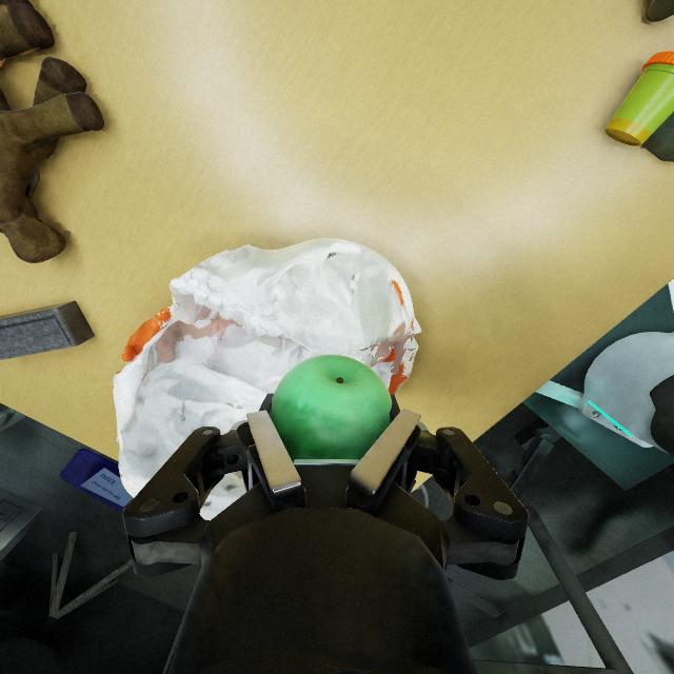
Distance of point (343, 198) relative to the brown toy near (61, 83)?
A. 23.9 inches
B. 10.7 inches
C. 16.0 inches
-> B
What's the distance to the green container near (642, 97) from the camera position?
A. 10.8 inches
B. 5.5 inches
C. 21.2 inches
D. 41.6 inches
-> A
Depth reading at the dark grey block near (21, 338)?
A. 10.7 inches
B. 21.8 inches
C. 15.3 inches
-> C
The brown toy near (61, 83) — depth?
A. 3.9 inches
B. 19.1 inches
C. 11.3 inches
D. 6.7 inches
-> C
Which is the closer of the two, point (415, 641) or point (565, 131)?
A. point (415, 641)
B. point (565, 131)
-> A
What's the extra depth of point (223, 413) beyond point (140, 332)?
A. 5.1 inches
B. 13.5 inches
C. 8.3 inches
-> A
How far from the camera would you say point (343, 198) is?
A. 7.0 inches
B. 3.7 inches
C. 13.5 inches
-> C
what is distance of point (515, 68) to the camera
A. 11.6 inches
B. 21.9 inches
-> A
